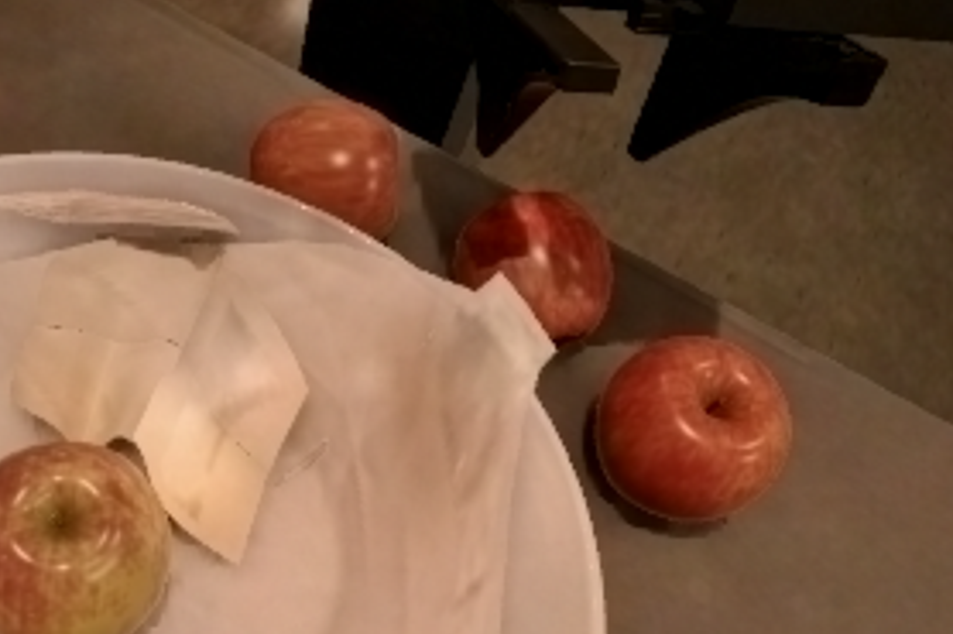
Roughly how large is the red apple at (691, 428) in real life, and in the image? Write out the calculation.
Physical size ~ 8.2 cm
Endpoints: (597, 428), (791, 428)
Size in the image = 791 - 597 = 194 px
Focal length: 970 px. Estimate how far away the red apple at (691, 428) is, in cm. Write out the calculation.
Depth = focal length * physical size / size in the image = 970 * 8.2 / 194 = 41.0 cm
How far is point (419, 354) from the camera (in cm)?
40.1
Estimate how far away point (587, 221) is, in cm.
45.6
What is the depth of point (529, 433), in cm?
37.4
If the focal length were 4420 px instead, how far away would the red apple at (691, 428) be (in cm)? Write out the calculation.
Depth = focal length * physical size / size in the image = 4420 * 8.2 / 194 = 186.8 cm
